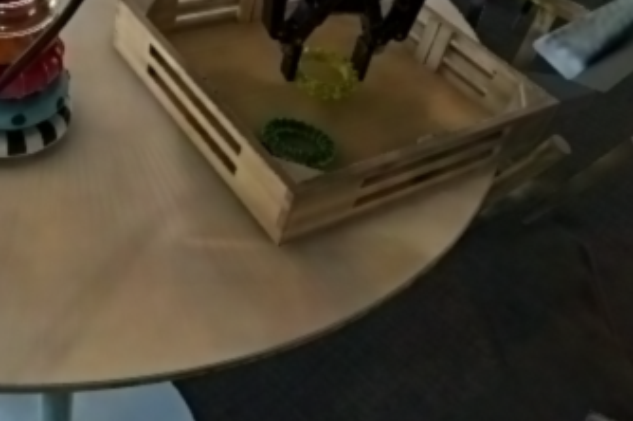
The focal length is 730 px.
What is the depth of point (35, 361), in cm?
43.9
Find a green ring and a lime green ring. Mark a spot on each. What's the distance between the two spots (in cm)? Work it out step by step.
Green ring: at (325, 141), depth ≈ 62.0 cm
Lime green ring: at (304, 76), depth ≈ 64.5 cm
Gap in the image plane ≈ 5.9 cm
Depth gap = 64.5 - 62.0 = 2.5 cm
Straight-line distance = √(gap in the image plane² + depth gap²) = √(5.9² + 2.5²) = 6.4 cm
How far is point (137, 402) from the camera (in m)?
1.569
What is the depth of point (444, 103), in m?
0.713
